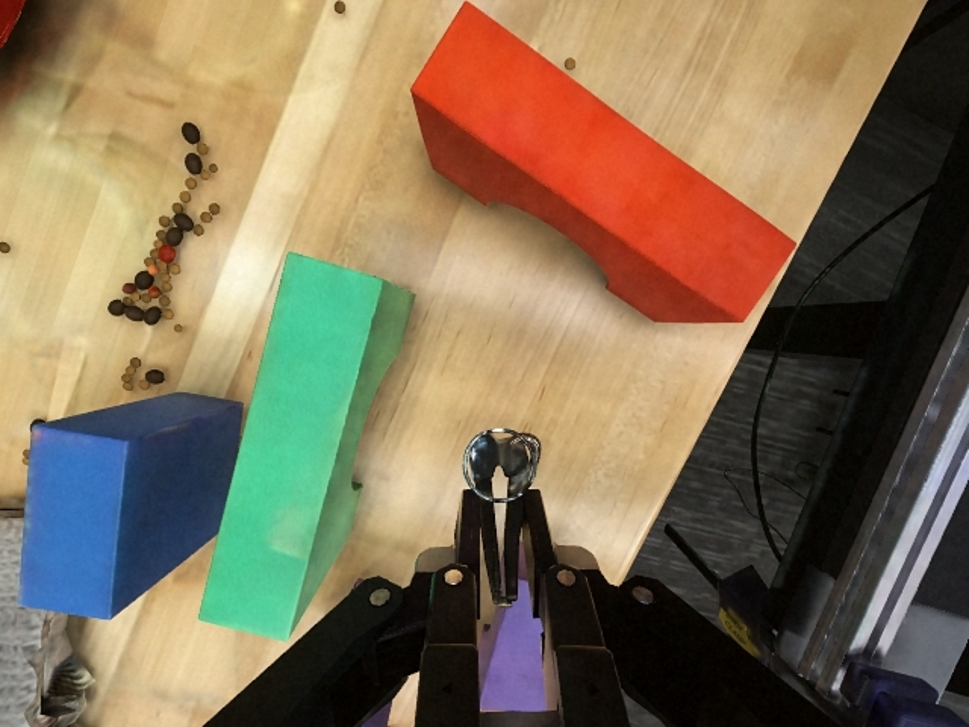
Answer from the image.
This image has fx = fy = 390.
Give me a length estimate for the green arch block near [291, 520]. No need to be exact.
Approx. 15 cm
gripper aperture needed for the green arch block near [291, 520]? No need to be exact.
Approx. 5 cm
